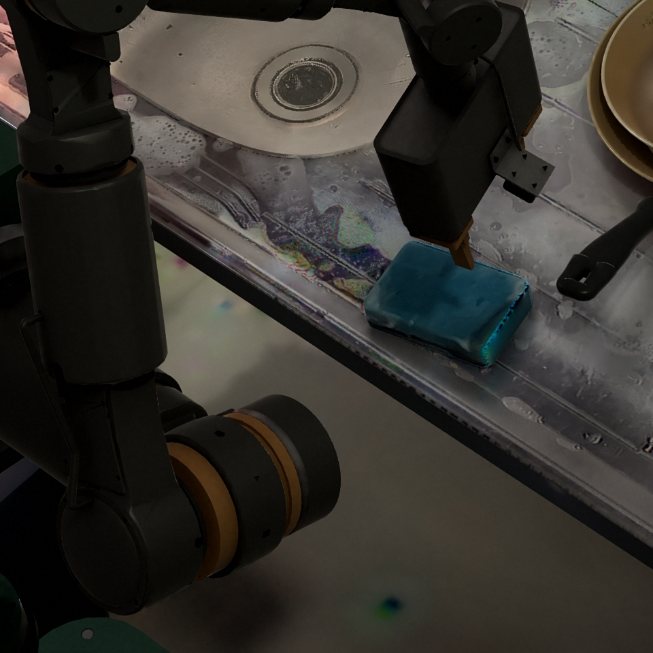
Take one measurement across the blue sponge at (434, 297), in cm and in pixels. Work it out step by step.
Real size ≈ 11.1 cm
Endpoints: (379, 278), (518, 328)
Size in pixels = √((518 - 379)² + (328 - 278)²) = 148 px
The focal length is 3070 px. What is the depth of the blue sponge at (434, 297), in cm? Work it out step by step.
Distance from the camera = focal length · real size / size in pixels = 3070 · 11.1 / 148 = 230.2 cm
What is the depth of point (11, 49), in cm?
252.8
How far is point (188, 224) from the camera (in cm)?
236.0
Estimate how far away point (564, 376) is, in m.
2.215
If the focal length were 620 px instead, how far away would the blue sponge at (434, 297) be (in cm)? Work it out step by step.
Distance from the camera = focal length · real size / size in pixels = 620 · 11.1 / 148 = 46.5 cm
